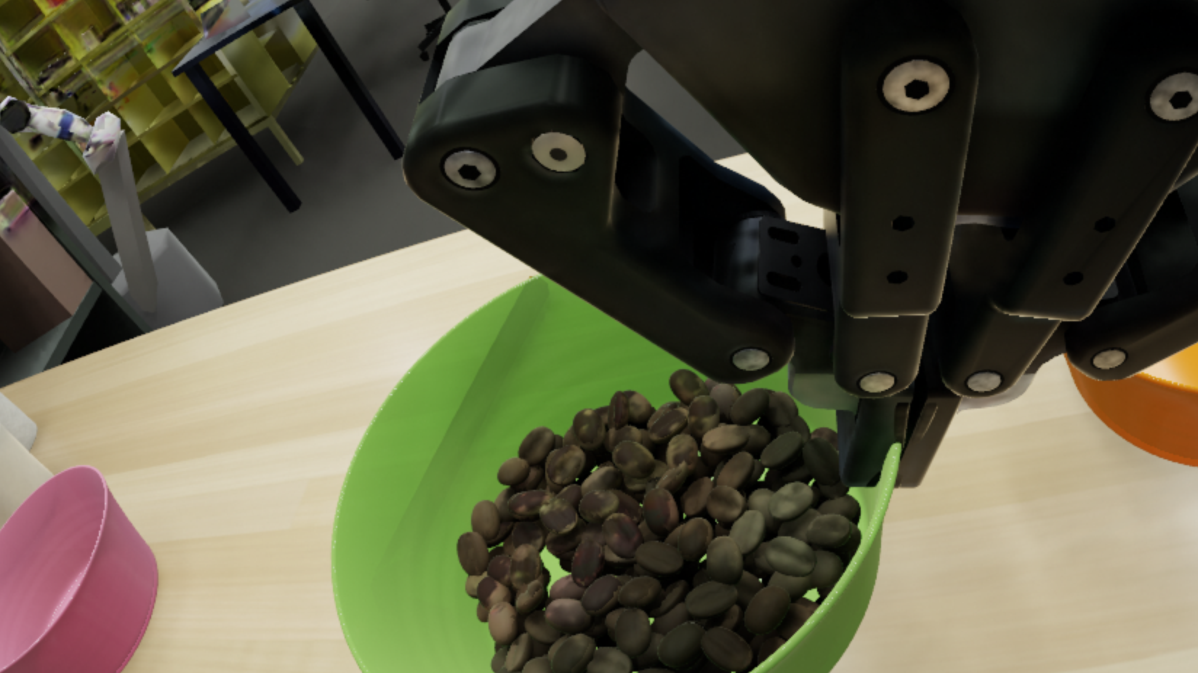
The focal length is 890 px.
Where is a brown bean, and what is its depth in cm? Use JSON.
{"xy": [502, 603], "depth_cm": 19.4}
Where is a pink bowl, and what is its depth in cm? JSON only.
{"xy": [34, 589], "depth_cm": 37.0}
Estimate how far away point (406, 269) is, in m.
0.46
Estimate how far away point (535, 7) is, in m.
0.08
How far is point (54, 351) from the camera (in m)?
1.29
